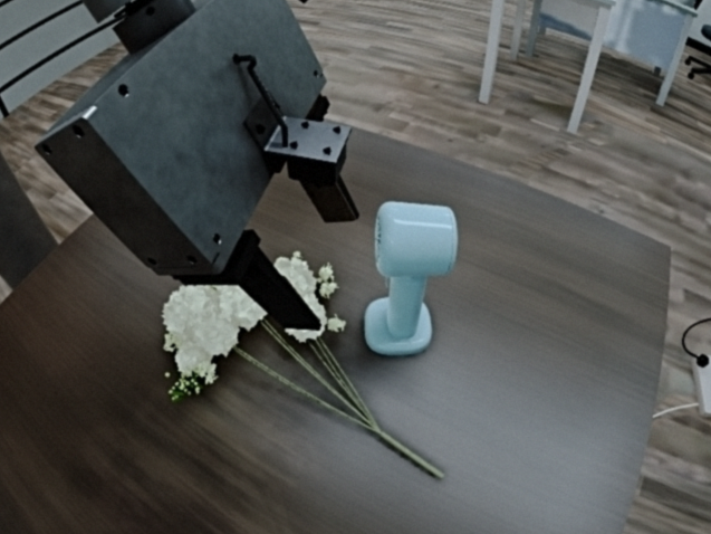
Depth reading at the point at 319,226?
57.6 centimetres.

Tell me if the white power strip located at 710,385 is nearer to the camera than 66 centimetres. Answer yes or no.
No.

Calculate the distance from the white power strip located at 710,385 to the light blue handheld fan located at 414,248.
142.9 centimetres.

Is the separation between the point at 413,322 and the camera under 30 centimetres? Answer yes or no.
No.

Check: the light blue handheld fan located at 414,248 nearer than 16 centimetres to camera? Answer yes or no.
No.

What is the depth value of the point at 596,509?
33.9 centimetres.

I want to know how far the point at 246,65 is from the camera.
18.5 centimetres.

how far is the point at 319,226 from the point at 246,65 in real life
39.3 centimetres.

